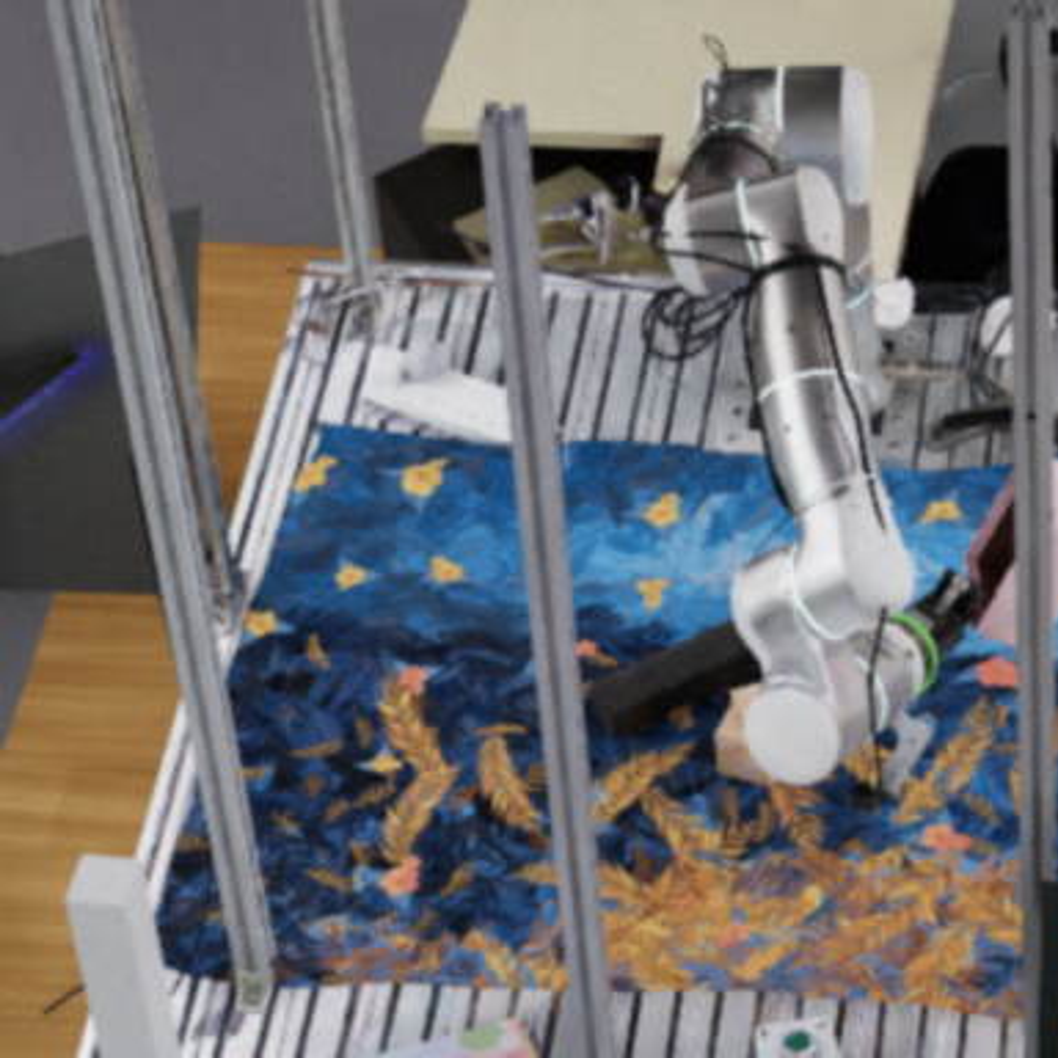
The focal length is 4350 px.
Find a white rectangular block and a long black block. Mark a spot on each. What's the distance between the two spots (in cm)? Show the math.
White rectangular block: at (406, 381), depth ~ 491.8 cm
Long black block: at (648, 698), depth ~ 451.5 cm
Offset in the image plane ~ 44.2 cm
Depth offset = 491.8 - 451.5 = 40.3 cm
Straight-line distance = sqrt(offset in the image plane**2 + depth offset**2) = sqrt(44.2**2 + 40.3**2) = 59.8 cm
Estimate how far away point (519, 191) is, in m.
3.300
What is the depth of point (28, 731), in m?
5.638
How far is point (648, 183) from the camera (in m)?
5.357
